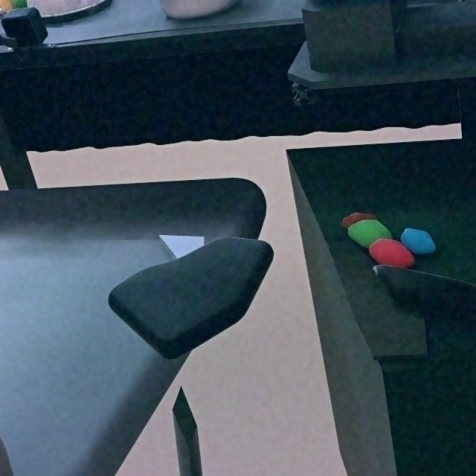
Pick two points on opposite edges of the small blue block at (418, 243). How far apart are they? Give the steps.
Real size ≈ 2.5 cm
Edges: (418, 230), (418, 253)
Apparent size = 253 - 230 = 23 px
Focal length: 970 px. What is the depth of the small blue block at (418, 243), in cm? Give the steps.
Distance = focal length · real size / apparent size = 970 · 2.5 / 23 = 105.4 cm
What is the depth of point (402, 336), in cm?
90.5
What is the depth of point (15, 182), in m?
2.285
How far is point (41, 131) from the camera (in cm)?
228.6
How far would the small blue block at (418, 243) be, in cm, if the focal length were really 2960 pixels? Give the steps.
Distance = focal length · real size / apparent size = 2960 · 2.5 / 23 = 321.7 cm
